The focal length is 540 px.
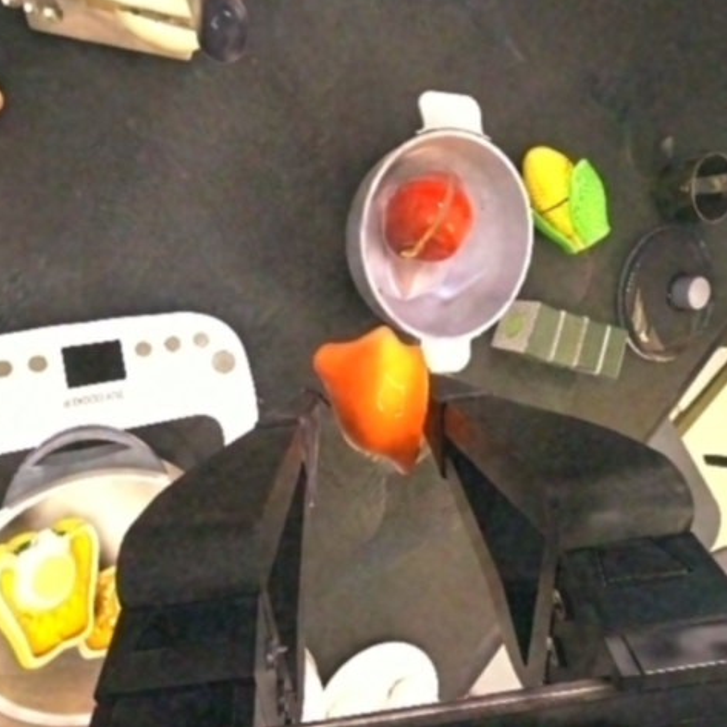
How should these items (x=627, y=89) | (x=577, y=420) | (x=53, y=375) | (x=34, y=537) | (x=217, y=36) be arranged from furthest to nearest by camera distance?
(x=627, y=89) > (x=53, y=375) > (x=34, y=537) > (x=217, y=36) > (x=577, y=420)

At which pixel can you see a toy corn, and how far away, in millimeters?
(558, 217), 368 millimeters

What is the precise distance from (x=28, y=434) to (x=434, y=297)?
247mm

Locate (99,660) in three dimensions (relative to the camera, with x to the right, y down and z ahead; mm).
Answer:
(-130, 146, 264)

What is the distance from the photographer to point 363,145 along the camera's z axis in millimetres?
333

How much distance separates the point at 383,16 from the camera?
326 millimetres

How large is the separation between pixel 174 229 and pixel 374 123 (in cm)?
14.1

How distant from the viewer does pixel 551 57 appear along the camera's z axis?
14.99 inches

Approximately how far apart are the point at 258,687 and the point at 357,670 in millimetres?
364

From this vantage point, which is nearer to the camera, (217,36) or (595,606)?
(595,606)

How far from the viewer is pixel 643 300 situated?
1.434 ft

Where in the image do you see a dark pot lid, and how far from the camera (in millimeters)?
[660, 288], 442 millimeters

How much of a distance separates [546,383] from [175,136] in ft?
1.03

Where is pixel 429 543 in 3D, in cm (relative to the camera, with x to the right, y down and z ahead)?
(4.9, 13.4, 40.2)

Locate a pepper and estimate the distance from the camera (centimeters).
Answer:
(46, 577), 23.5 centimeters

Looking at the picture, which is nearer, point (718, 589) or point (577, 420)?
point (718, 589)

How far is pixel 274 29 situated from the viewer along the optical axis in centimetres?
30.1

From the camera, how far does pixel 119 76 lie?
273 millimetres

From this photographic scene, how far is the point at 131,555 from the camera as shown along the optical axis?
73 millimetres

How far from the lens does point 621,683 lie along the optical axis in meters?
0.06
